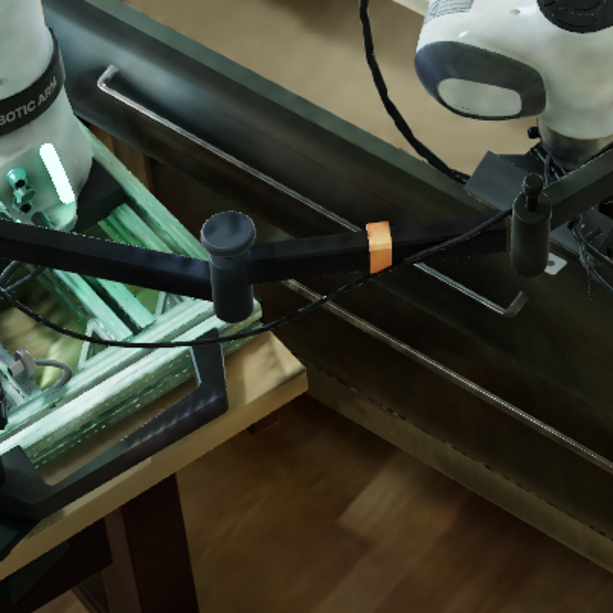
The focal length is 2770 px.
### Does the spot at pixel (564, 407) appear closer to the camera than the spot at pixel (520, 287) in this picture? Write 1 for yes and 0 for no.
0

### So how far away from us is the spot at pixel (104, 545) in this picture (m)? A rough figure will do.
2.4 metres.

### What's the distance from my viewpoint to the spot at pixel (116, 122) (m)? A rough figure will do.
2.7 metres.

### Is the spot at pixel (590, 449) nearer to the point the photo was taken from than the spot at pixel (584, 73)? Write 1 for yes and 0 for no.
0

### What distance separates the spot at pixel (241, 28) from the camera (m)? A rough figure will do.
2.8 metres.

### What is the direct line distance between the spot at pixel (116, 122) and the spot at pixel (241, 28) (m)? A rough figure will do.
0.2 metres.

